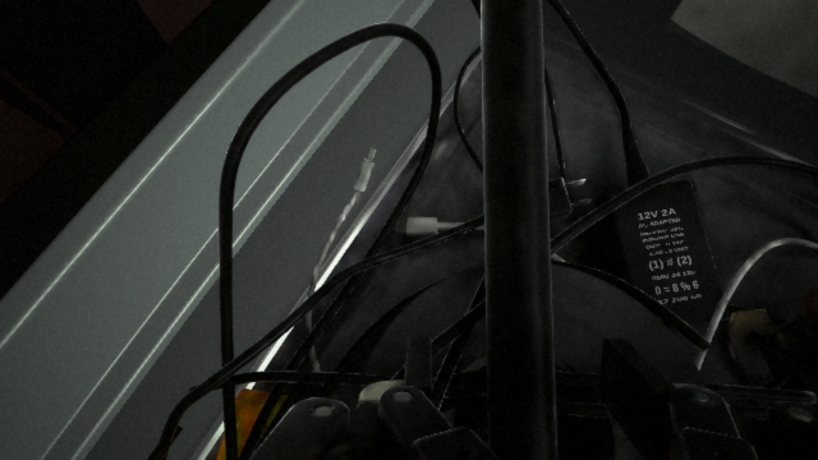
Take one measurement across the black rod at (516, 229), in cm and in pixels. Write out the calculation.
True size ~ 2.4 cm
Edge pixels: (484, 231), (549, 229)
Size in pixels = sqrt((549 - 484)**2 + (231 - 229)**2) = 65 px
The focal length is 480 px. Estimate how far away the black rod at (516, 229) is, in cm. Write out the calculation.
Distance from the camera = focal length * true size / size in pixels = 480 * 2.4 / 65 = 17.7 cm
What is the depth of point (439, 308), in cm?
22.8
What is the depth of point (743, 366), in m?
0.274
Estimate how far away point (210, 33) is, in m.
0.383
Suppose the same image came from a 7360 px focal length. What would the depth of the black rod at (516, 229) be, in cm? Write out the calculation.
Distance from the camera = focal length * true size / size in pixels = 7360 * 2.4 / 65 = 271.8 cm
